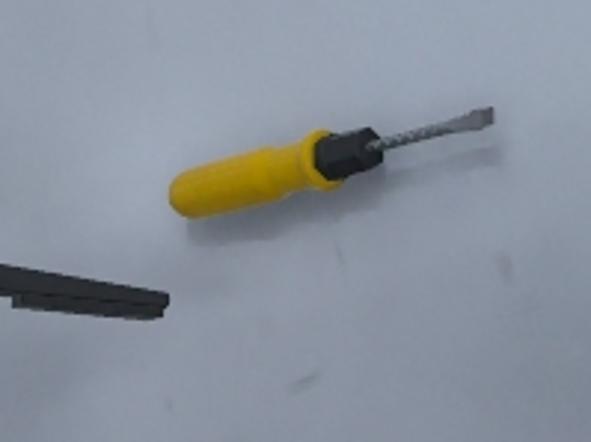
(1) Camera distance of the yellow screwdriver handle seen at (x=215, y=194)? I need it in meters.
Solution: Approx. 0.479m
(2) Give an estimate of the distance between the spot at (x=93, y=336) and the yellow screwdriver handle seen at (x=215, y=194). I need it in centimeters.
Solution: Approx. 9.8cm
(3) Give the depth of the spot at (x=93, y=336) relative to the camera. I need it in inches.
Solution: Approx. 21.5in
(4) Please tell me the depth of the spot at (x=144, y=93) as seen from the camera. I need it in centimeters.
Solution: Approx. 54.8cm
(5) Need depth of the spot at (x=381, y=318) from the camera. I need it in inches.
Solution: Approx. 17.3in
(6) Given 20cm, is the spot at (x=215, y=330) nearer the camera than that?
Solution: No
